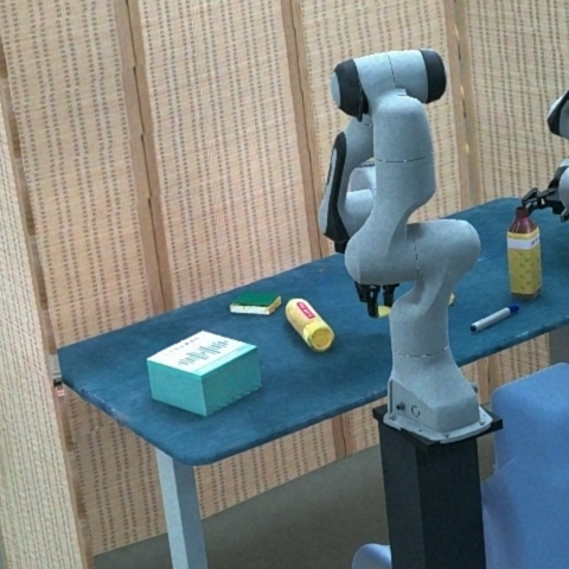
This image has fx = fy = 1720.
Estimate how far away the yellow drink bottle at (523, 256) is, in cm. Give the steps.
Real span ≈ 20.8 cm
Opposite edges: (521, 206), (526, 298)
Span in the image = √((526 - 521)² + (298 - 206)²) = 92 px
Distance = focal length × real span / span in the image = 1720 × 20.8 / 92 = 388.9 cm
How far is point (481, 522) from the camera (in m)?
3.441
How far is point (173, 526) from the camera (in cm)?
380.8
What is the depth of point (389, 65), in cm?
319.8
